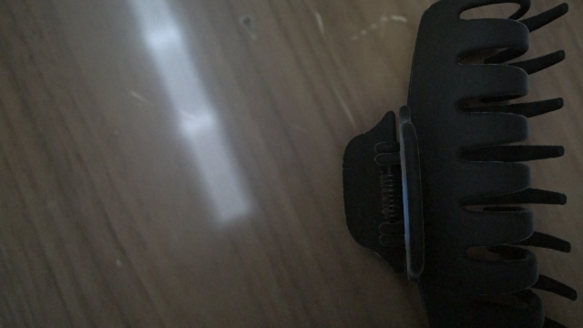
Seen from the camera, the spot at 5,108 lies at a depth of thirteen centimetres.
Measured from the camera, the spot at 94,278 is thirteen centimetres away.
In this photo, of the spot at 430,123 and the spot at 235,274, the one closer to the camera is the spot at 430,123.
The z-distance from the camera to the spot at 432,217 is ten centimetres.
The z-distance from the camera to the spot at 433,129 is ten centimetres.
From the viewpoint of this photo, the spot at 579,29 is thirteen centimetres away.
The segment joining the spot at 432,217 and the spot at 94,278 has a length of eleven centimetres.
